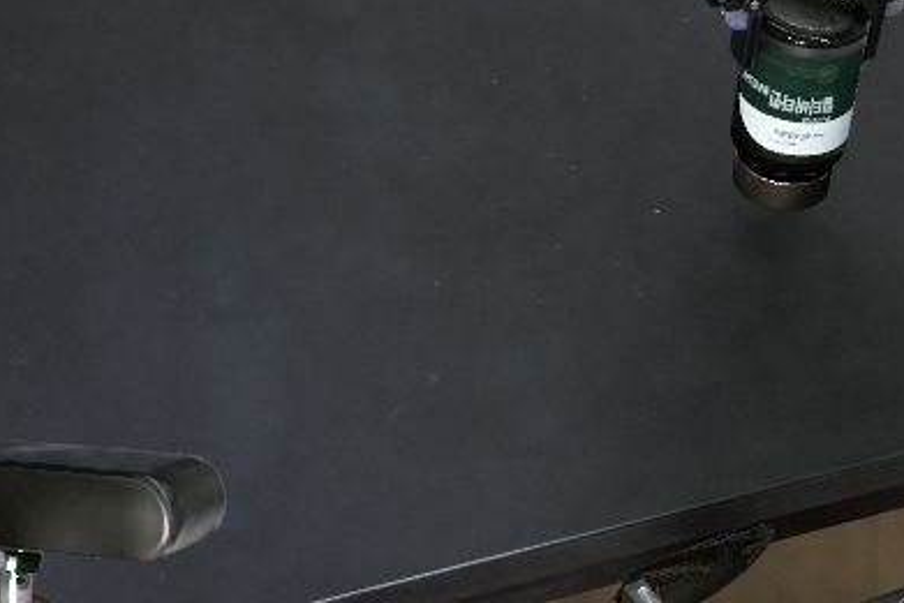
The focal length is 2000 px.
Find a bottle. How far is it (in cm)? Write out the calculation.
Pixel: (814, 33)
Opposite edges: (749, 69), (857, 90)
Apparent span = √((857 − 749)² + (90 − 69)²) = 110 px
True span ≈ 5.9 cm
Depth = focal length × true span ÷ apparent span = 2000 × 5.9 ÷ 110 = 107.3 cm
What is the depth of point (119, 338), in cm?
102.7
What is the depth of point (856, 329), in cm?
106.4
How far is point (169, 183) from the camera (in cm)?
113.5
